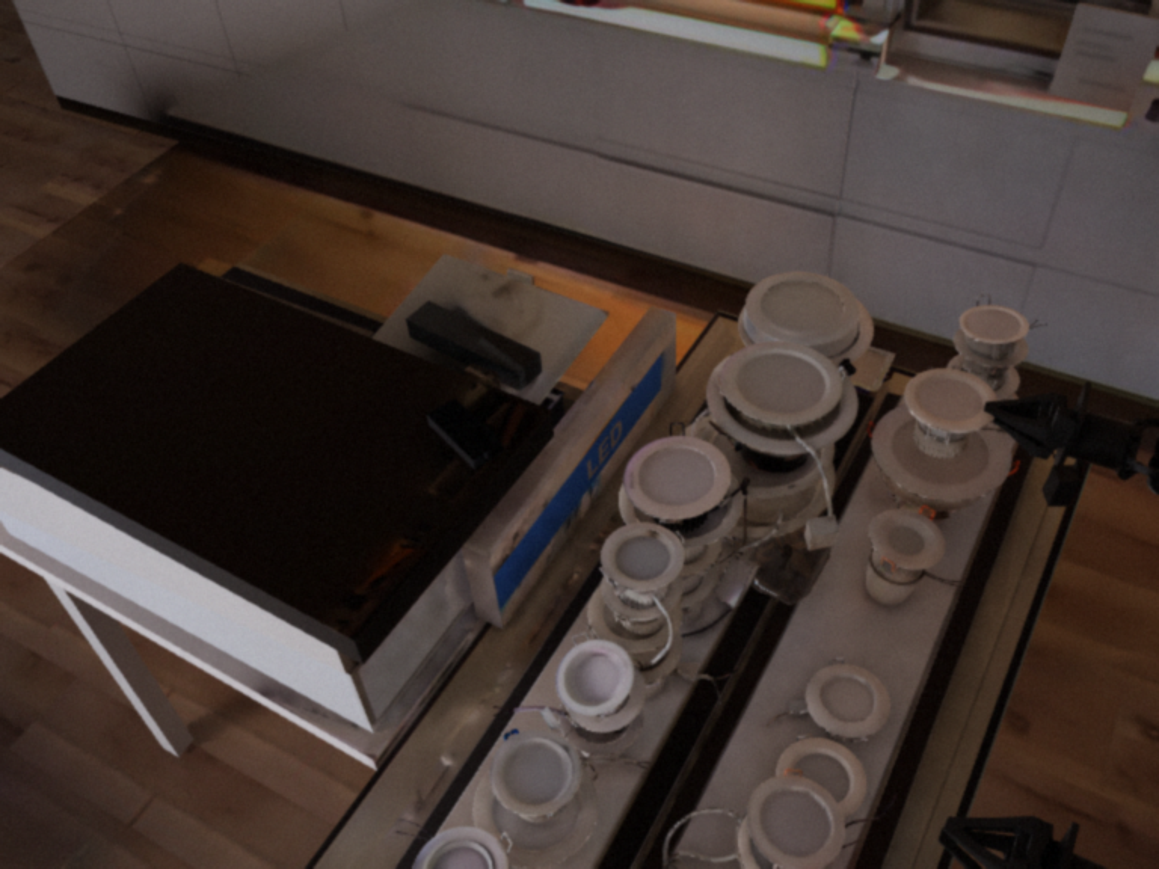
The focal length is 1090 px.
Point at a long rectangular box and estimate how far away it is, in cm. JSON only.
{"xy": [574, 445], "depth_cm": 148.2}
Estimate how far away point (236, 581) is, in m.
1.172
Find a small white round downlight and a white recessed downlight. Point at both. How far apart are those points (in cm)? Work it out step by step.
Small white round downlight: pixel (866, 706), depth ≈ 122.8 cm
White recessed downlight: pixel (939, 418), depth ≈ 127.6 cm
Offset in the image plane ≈ 34.0 cm
Depth offset = 127.6 - 122.8 = 4.8 cm
Straight-line distance = √(offset in the image plane² + depth offset²) = √(34.0² + 4.8²) = 34.3 cm
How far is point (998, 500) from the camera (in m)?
1.504
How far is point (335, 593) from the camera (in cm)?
113.8
